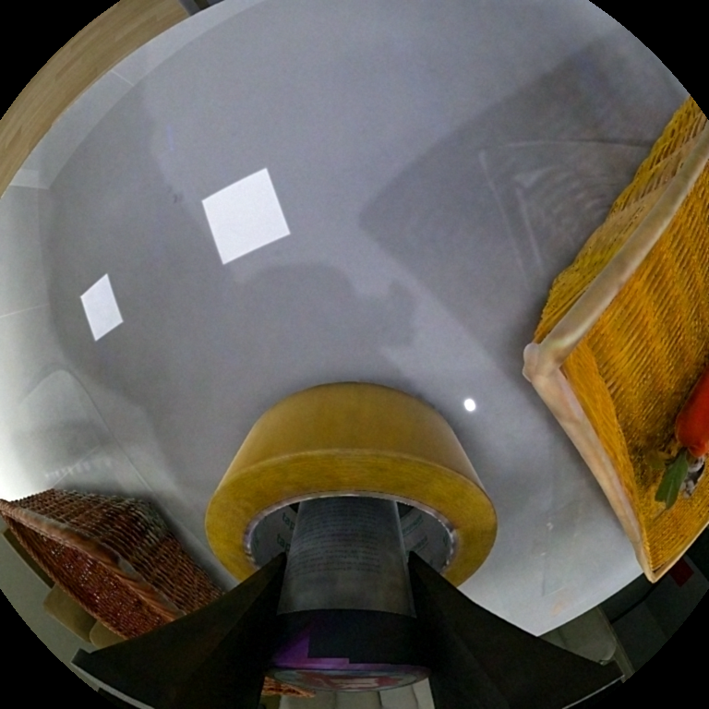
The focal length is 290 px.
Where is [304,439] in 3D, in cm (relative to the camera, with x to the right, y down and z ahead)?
(-1.4, 2.4, 8.0)

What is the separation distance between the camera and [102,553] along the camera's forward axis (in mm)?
78

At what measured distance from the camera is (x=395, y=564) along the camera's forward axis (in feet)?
0.247

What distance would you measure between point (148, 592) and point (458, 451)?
0.538ft

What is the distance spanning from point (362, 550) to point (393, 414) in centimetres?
4.6

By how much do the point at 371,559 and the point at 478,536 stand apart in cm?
4.2

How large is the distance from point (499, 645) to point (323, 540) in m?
0.062

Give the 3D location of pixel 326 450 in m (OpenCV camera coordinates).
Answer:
(-0.007, 0.025, 0.073)

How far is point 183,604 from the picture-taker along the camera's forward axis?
0.108 metres

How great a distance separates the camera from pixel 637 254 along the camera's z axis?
0.037 metres

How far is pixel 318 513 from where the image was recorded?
3.70 inches

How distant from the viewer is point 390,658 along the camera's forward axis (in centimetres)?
4.1

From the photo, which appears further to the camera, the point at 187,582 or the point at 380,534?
the point at 187,582

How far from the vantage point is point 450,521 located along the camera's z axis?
83mm

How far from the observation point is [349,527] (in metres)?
0.085

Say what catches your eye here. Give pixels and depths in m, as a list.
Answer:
- brown basket (112, 531): 0.100 m

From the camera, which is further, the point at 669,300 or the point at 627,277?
the point at 669,300

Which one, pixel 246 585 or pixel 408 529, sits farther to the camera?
pixel 408 529
